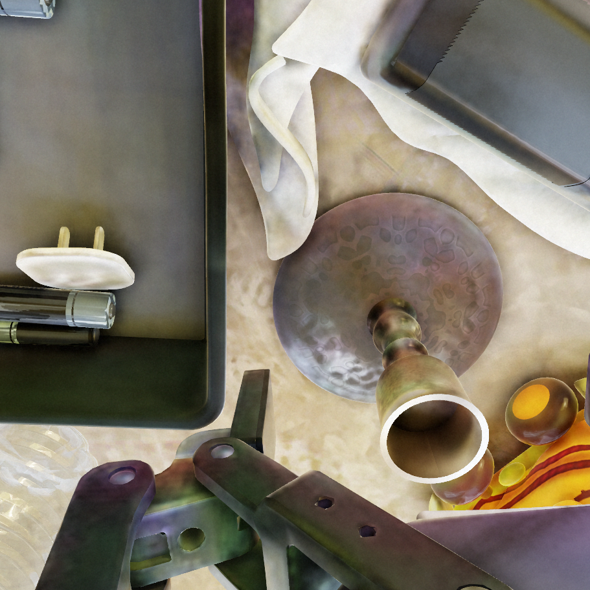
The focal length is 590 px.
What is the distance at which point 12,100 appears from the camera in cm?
20.5

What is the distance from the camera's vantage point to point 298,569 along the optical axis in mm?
94

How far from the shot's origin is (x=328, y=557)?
83 mm

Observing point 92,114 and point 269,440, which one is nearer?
point 269,440

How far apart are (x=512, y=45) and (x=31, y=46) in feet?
0.508

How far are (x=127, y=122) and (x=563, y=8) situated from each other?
142 mm

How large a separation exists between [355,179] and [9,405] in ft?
0.491

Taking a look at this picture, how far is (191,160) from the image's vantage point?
8.42 inches

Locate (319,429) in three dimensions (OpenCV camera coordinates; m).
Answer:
(0.011, 0.061, 0.269)

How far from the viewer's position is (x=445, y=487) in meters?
0.251

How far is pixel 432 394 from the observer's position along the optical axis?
0.154 metres

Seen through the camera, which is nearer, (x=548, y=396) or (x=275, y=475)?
(x=275, y=475)

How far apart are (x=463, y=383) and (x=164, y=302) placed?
0.440ft

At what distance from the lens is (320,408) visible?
0.265 metres

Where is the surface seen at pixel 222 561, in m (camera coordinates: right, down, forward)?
(-0.014, 0.053, 0.117)

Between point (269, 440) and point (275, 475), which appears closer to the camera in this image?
point (275, 475)

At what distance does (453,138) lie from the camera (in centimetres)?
20.1
